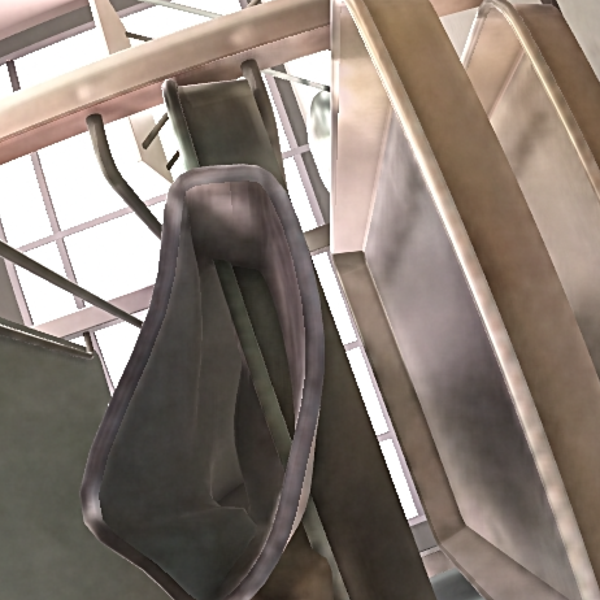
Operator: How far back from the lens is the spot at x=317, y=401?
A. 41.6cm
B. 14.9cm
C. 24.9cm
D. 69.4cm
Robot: C
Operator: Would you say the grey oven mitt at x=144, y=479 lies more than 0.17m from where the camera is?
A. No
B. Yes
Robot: B
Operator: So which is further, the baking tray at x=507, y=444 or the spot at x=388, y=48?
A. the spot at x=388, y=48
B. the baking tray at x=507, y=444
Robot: B
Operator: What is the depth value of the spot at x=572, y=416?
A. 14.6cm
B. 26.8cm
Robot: B
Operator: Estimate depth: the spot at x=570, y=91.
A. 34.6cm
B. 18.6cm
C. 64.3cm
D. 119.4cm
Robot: A
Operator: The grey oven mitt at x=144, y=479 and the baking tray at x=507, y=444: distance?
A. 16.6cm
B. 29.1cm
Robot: B
